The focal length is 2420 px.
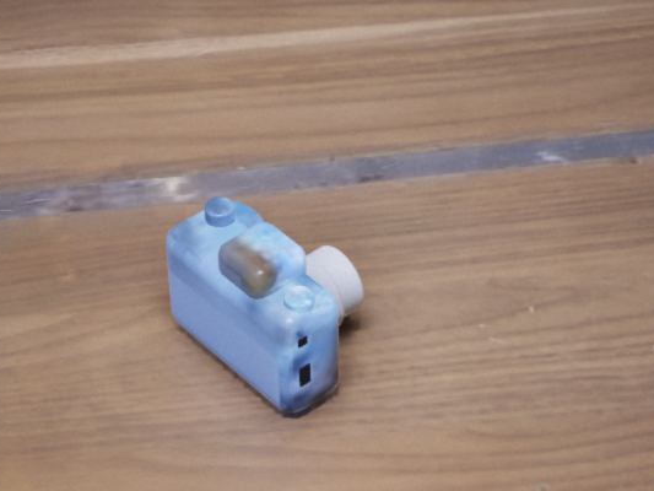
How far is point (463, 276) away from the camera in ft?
3.28

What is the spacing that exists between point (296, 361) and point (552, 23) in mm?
278

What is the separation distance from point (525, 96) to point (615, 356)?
0.548ft

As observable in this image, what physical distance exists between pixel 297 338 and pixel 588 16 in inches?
11.45

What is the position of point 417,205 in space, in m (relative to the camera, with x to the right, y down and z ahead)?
(0.039, -0.017, 1.032)

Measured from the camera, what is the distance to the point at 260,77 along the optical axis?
3.605 feet

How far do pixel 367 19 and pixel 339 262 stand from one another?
0.683 feet

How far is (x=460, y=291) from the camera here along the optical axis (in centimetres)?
99.2

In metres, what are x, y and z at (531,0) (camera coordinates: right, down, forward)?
(0.096, -0.115, 1.138)

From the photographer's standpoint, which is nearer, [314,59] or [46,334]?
[46,334]

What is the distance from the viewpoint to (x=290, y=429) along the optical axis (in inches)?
36.90

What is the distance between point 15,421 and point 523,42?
1.041ft

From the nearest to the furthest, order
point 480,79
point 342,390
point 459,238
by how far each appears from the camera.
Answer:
point 342,390 < point 459,238 < point 480,79

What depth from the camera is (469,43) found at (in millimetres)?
1114

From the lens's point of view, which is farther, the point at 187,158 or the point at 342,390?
the point at 187,158

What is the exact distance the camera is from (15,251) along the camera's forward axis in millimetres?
1016

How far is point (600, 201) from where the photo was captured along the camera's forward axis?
103.1 cm

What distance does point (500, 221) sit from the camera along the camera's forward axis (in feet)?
3.36

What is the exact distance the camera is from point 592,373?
0.96 metres

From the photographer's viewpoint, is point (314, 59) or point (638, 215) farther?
point (314, 59)

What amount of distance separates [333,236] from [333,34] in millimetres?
139

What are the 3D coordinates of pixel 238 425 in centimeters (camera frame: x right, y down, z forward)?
(-3.4, 7.0, 93.9)

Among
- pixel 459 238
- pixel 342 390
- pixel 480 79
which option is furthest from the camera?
pixel 480 79
